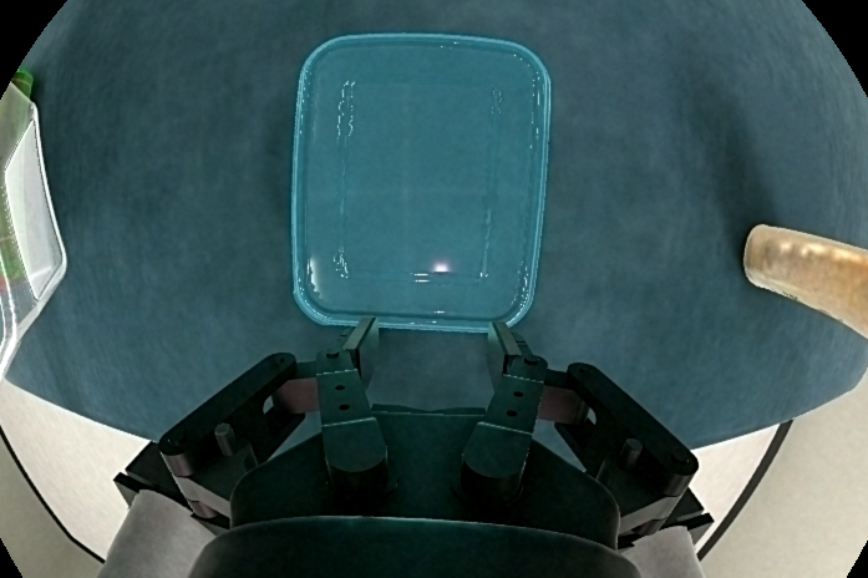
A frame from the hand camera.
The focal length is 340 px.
If I want the fingers aimed exactly at the lid at <448, 207>, how do I shift them without going forward (cm)?
0.7 cm right and 6.0 cm up in the end effector's frame.
How much does the wrist need to advance for the fingertips to be even with the lid at <448, 207> (cm)?
0.9 cm forward.
Sideways and up-down adjustment to point the claw at the surface at <757, 238> (cm)?
Move 20.0 cm right and 6.3 cm up to align with the surface at <757, 238>.
From the wrist camera view, is the surface at <747, 196> on the gripper's left side? Write 1 for yes and 0 for no.
0
Q: fingertip offset to the surface at <179, 183> in gripper frame (cm)?
14.3 cm left, 8.6 cm up and 1.4 cm forward in the gripper frame.
Along the gripper's axis, how far is the surface at <757, 238> ahead of the jaws (cm)?
0.6 cm forward.
